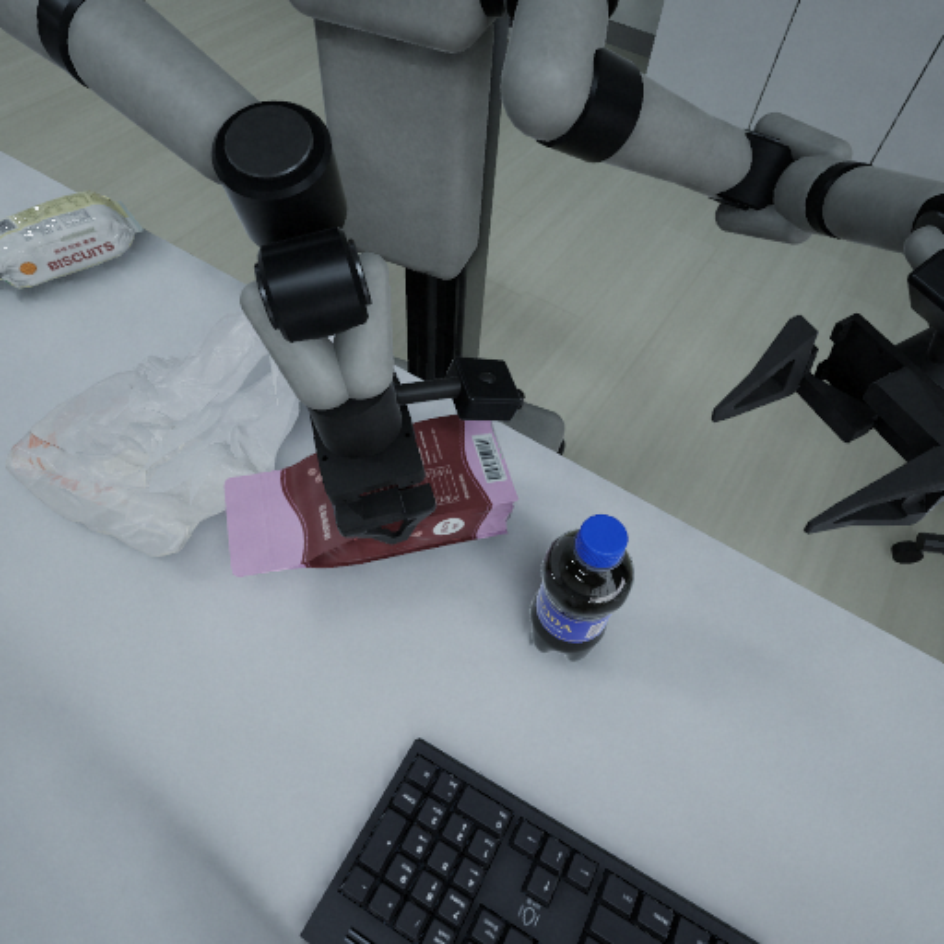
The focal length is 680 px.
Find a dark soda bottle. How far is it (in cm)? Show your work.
Position in the image: (587, 600)
Edge pixels: (542, 581), (611, 614)
Span in pixels = √((611 - 542)² + (614 - 581)²) = 76 px
True span ≈ 5.0 cm
Distance from the camera = focal length · true span / span in pixels = 680 · 5.0 / 76 = 44.7 cm
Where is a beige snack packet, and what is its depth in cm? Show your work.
Position in the image: (28, 236)
Edge pixels: (53, 199), (77, 270)
Span in pixels = √((77 - 53)² + (270 - 199)²) = 75 px
True span ≈ 8.4 cm
Distance from the camera = focal length · true span / span in pixels = 680 · 8.4 / 75 = 76.2 cm
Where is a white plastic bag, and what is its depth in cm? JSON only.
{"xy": [144, 463], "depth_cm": 57.1}
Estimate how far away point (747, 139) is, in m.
0.671
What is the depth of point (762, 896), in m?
0.449
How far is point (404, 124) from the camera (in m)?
0.711
